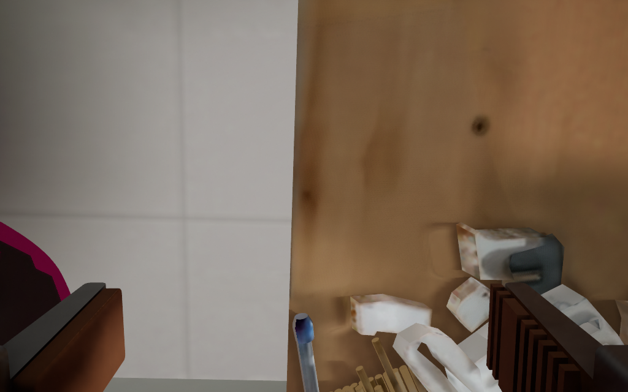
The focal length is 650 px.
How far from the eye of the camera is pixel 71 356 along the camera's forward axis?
0.095 metres

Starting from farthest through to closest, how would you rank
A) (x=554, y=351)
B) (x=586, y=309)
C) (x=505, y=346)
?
(x=586, y=309) > (x=505, y=346) > (x=554, y=351)

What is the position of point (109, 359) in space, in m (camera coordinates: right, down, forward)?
(-0.036, 0.028, 0.113)

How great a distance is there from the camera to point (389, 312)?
1.096 ft

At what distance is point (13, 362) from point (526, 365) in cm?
7.5

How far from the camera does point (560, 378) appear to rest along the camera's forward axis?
8.5 cm

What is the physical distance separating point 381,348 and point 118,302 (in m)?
0.238

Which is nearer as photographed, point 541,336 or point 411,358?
point 541,336

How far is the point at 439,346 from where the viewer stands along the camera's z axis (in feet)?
1.065

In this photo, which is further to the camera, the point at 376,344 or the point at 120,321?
the point at 376,344

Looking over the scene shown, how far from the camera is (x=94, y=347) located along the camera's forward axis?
4.14 inches

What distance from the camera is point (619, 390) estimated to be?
2.97 inches

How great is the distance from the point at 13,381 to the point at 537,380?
72mm

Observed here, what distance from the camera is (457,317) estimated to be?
0.337 m

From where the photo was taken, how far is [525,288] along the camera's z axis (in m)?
0.118

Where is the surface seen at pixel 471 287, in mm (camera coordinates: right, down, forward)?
(80, 47, 332)
